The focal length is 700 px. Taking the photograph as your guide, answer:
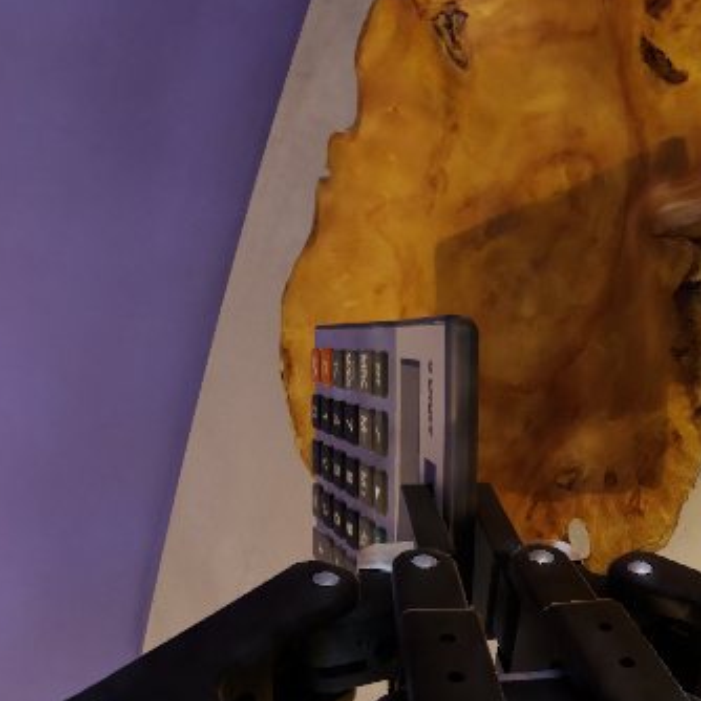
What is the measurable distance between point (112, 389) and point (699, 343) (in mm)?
423

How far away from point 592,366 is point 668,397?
0.172 feet

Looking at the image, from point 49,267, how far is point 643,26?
0.376 meters

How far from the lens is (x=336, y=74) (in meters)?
0.413

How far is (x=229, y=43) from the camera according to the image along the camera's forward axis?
0.435 metres

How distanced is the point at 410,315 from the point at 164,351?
245 mm

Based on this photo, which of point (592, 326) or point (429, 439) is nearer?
point (429, 439)

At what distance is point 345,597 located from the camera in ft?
0.364

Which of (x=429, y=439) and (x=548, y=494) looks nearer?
(x=429, y=439)

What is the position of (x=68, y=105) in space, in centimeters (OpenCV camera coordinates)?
(-17.3, -15.2, 39.1)

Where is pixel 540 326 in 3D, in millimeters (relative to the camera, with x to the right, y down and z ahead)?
(81, -11, 292)

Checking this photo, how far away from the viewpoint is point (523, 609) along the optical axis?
113 mm

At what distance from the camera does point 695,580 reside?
111 mm

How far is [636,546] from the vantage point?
216mm

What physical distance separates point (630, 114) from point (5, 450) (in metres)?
0.458

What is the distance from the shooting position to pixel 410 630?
94 mm

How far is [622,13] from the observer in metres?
0.234

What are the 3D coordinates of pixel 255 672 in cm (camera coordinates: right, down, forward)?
(-1.4, 4.8, 9.6)

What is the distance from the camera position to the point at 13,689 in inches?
22.85
